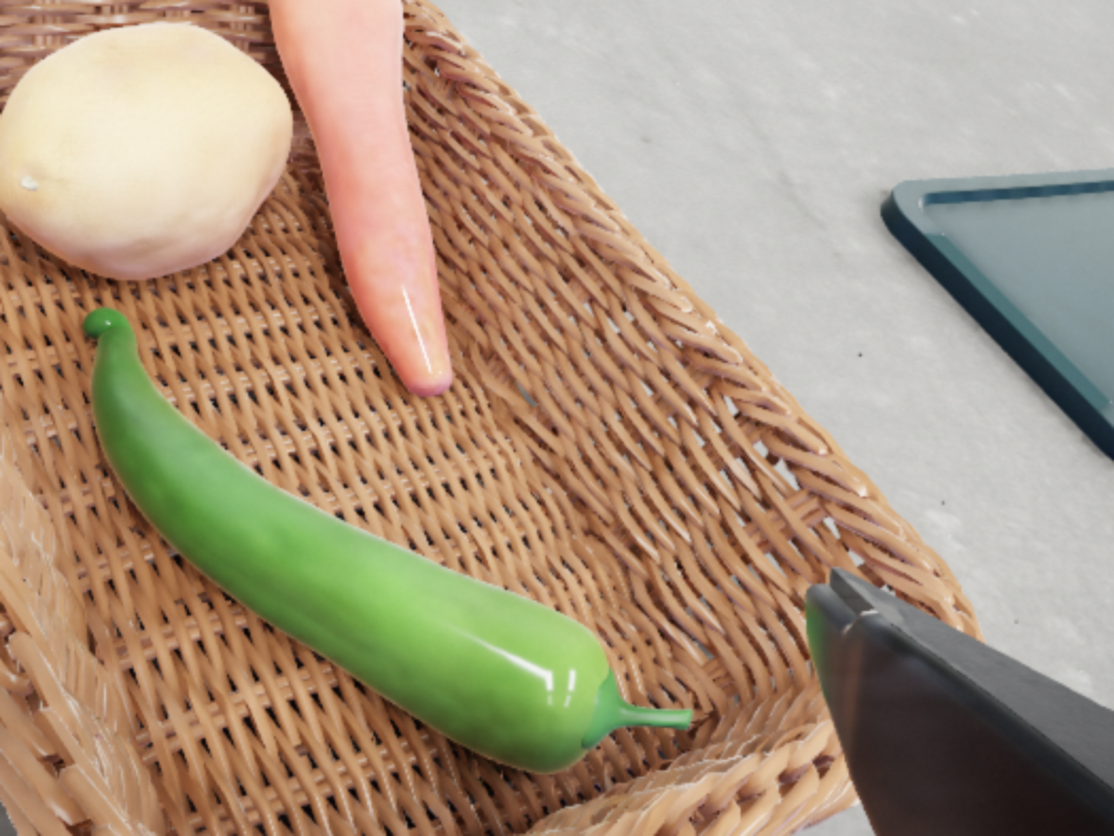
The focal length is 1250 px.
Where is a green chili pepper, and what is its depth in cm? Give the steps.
Pixel: (512, 652)
Endpoints: (91, 398), (600, 742)
Size in the image = √((600 - 91)² + (742 - 398)²) = 614 px
Actual size ≈ 13.2 cm
Depth = focal length × actual size / size in the image = 1250 × 13.2 / 614 = 26.9 cm
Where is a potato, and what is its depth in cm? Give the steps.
Pixel: (194, 128)
Endpoints: (29, 72), (249, 222)
Size in the image = √((249 - 29)² + (222 - 72)²) = 266 px
Actual size ≈ 6.4 cm
Depth = focal length × actual size / size in the image = 1250 × 6.4 / 266 = 30.1 cm
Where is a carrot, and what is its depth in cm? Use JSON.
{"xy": [368, 187], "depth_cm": 33.7}
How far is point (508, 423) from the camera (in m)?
0.339
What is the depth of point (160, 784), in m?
0.244
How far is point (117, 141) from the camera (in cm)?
29.3
